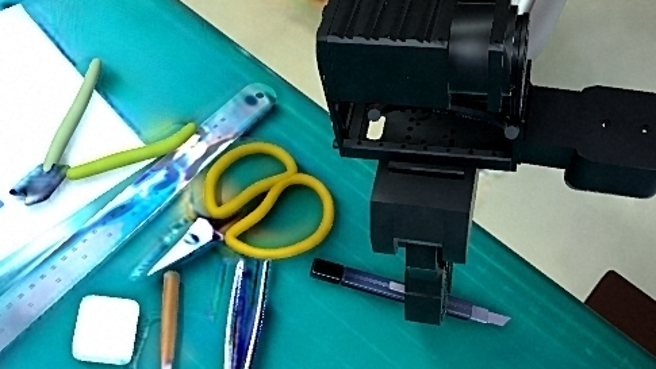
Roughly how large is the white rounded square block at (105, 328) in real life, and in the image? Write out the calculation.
Real size ≈ 4.6 cm
Endpoints: (100, 361), (110, 297)
Size in the image = √((110 - 100)² + (361 - 297)²) = 65 px
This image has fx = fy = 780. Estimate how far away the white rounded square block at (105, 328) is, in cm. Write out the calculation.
Depth = focal length × real size / size in the image = 780 × 4.6 / 65 = 55.2 cm
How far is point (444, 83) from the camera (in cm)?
35.6
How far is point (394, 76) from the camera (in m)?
0.359
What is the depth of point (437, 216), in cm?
41.8
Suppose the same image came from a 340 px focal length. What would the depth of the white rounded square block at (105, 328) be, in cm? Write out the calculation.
Depth = focal length × real size / size in the image = 340 × 4.6 / 65 = 24.1 cm
